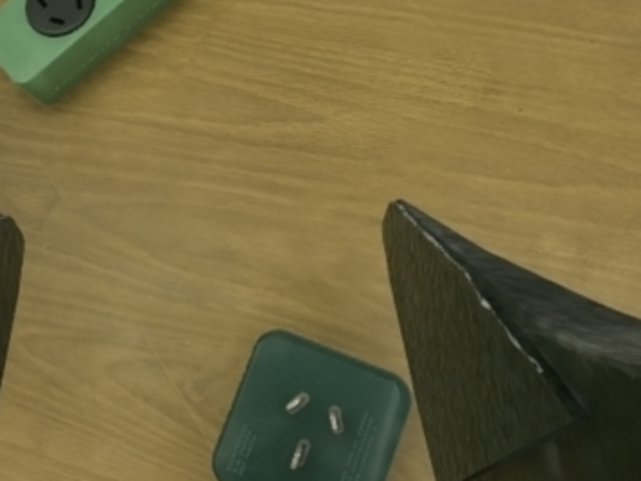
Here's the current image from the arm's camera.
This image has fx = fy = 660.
nearer of the dark green travel adapter at column 277, row 453 and the green power strip at column 88, row 8 - The dark green travel adapter.
distance from the dark green travel adapter at column 277, row 453 to the green power strip at column 88, row 8 - 215 millimetres.
distance from camera to pixel column 525, row 183 - 295 millimetres.
